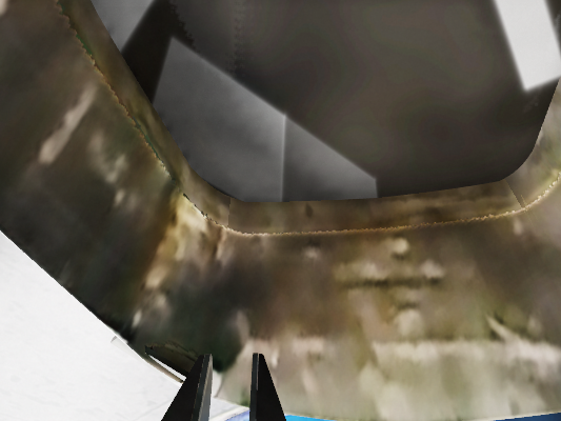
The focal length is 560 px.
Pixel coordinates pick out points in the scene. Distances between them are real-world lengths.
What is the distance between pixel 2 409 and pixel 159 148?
15.39 inches

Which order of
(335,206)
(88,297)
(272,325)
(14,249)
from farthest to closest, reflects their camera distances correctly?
1. (14,249)
2. (335,206)
3. (272,325)
4. (88,297)

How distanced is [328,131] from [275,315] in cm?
7.6

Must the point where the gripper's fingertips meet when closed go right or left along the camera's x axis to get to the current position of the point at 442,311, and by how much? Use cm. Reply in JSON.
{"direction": "right", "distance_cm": 7.3}

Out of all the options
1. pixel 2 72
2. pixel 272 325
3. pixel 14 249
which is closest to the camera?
pixel 2 72

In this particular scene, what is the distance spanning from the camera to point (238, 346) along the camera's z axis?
0.22m

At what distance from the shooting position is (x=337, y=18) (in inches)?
7.32

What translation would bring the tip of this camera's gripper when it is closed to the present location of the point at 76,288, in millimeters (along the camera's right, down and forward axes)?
(-48, -11, 32)

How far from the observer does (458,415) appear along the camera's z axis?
192mm

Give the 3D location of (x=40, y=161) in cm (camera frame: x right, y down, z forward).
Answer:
(-6.6, -1.4, 15.4)

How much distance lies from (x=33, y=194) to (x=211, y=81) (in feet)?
0.27

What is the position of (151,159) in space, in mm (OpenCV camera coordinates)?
(-48, -19, 208)

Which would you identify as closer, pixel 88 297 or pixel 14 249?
pixel 88 297

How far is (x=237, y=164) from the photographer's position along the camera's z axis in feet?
0.78

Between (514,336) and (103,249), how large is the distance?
14.6 centimetres

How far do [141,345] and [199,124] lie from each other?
8.8 cm

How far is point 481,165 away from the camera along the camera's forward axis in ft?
0.77

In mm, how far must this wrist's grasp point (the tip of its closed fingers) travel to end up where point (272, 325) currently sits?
96

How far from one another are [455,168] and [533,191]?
3.1 centimetres

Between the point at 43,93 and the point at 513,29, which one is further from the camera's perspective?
the point at 513,29

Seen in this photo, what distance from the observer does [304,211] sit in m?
0.25

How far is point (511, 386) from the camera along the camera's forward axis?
0.19m

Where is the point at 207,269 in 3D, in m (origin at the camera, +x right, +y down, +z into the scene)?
(-0.030, 0.024, 0.228)

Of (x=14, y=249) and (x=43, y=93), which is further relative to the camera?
(x=14, y=249)

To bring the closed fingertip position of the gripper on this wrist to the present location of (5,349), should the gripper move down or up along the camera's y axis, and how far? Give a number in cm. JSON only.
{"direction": "down", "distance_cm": 6.8}

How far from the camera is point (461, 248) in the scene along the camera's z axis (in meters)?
0.23

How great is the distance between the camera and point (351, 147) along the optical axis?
22.8 centimetres
